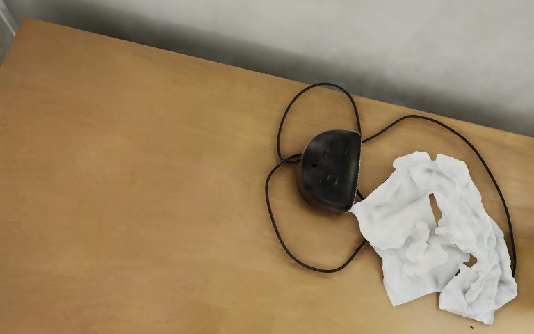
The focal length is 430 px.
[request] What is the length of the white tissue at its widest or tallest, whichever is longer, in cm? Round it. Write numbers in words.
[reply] twenty centimetres
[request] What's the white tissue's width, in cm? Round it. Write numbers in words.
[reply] fourteen centimetres
